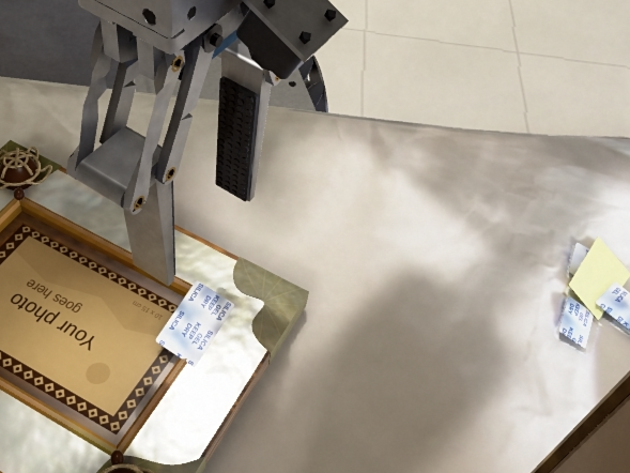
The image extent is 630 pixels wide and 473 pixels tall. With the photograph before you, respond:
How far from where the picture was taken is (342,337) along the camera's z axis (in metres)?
0.439

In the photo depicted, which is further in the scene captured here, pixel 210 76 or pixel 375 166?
pixel 210 76

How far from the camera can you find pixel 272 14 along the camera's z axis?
23.4 cm

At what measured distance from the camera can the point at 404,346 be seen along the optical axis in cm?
44.1

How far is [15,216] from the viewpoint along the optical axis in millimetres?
446

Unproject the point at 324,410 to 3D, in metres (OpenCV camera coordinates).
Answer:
(0.005, 0.099, 0.410)

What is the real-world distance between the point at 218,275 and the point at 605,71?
4.119 ft

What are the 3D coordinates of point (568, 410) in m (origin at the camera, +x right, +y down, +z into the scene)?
(0.148, 0.102, 0.429)

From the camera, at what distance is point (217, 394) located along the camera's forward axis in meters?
0.387

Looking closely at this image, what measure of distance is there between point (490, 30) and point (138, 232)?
51.92 inches

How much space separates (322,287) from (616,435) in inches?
14.04

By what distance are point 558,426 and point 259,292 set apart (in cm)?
19.0

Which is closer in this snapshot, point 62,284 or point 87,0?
point 87,0

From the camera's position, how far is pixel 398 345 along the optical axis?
0.441 metres

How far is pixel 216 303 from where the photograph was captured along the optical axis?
415mm

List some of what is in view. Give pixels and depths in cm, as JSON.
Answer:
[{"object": "silica gel packet", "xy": [177, 334], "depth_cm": 40.2}]

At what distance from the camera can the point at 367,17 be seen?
57.88 inches

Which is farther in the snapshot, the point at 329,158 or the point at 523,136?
the point at 523,136
